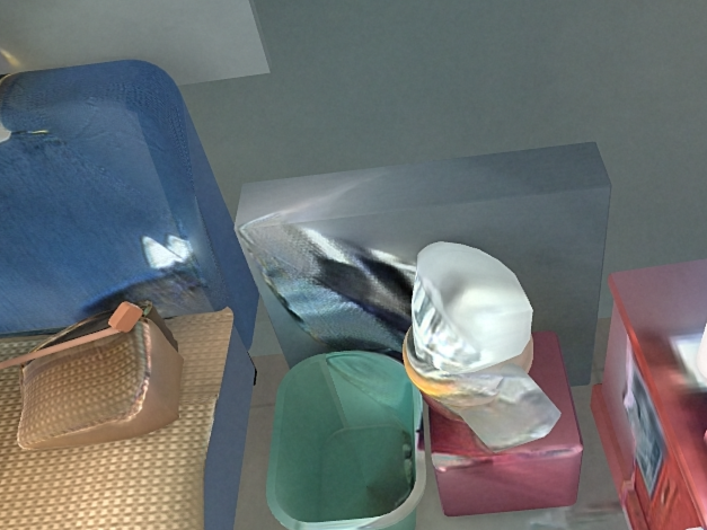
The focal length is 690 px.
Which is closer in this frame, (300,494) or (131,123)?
(131,123)

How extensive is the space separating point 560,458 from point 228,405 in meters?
0.586

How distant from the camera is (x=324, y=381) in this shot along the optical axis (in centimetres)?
141.7

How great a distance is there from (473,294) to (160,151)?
527 mm

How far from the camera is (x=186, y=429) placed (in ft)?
3.608

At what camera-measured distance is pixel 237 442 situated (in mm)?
1234

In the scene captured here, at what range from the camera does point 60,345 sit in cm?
112.4

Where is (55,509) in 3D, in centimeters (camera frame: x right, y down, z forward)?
(-44.2, 36.6, 104.6)

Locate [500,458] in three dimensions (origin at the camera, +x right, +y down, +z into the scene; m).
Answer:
(0.253, 0.334, 1.156)

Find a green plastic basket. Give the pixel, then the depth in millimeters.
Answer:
(359,473), 1416 millimeters

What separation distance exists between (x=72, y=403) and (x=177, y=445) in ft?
0.545

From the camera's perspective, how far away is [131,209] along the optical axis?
116.0 cm

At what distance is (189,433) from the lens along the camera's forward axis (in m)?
1.093

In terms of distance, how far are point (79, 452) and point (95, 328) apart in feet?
0.650

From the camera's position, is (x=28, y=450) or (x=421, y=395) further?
(x=421, y=395)

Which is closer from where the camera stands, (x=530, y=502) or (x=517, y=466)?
(x=517, y=466)

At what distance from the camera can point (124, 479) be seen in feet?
3.446

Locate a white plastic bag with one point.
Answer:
[469,299]

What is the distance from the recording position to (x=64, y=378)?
109.9cm

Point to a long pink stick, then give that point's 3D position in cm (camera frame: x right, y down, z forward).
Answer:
(124, 318), at (-34.6, 8.4, 108.8)
